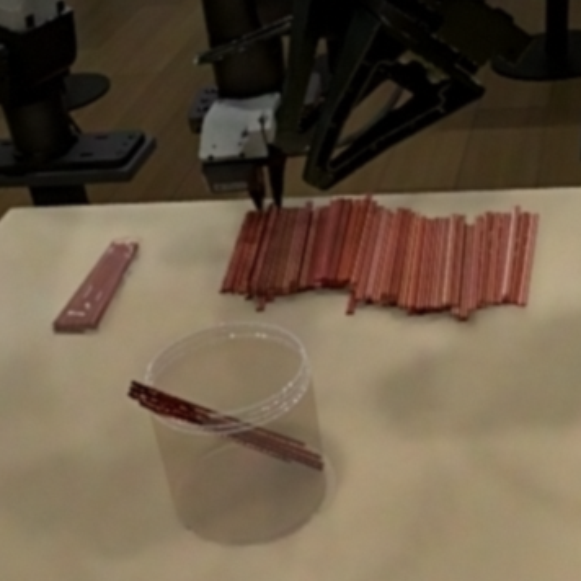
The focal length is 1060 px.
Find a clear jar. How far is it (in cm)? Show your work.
Position in the image: (266, 488)
Opposite edges: (215, 324), (263, 538)
Size in the image = √((263 − 215)² + (538 − 324)²) = 219 px
Physical size ≈ 12.5 cm
Distance = focal length × physical size / size in the image = 1060 × 12.5 / 219 = 60.5 cm
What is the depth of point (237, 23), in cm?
78.9
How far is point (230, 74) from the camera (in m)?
0.82
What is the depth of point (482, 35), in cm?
42.7
